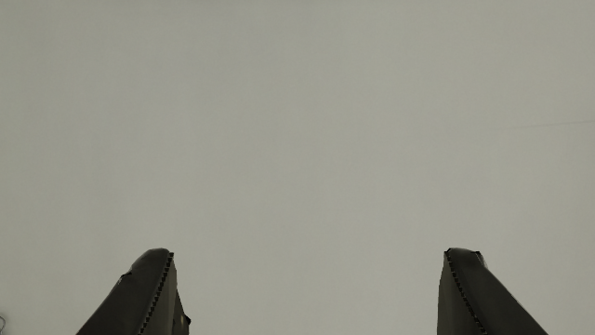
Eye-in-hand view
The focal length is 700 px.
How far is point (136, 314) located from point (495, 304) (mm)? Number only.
45
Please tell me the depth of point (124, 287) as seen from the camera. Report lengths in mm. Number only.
93
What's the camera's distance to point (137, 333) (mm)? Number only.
83
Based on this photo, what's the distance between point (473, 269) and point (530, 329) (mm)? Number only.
16
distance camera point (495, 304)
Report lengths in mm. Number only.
89
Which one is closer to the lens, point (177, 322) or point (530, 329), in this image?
point (530, 329)
